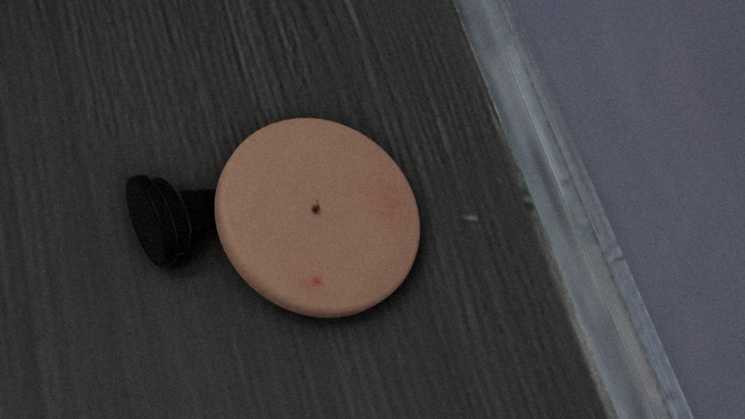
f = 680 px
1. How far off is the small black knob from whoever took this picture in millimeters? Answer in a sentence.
Along the camera's viewing axis, the small black knob is 163mm out.
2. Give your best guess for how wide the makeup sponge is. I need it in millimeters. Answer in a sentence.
Measured across, the makeup sponge comes to 55mm.
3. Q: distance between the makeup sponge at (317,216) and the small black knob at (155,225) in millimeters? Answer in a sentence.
The makeup sponge at (317,216) and the small black knob at (155,225) sit about 40mm from each other.
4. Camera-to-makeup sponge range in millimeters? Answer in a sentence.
The makeup sponge appears at a camera distance of 178mm.
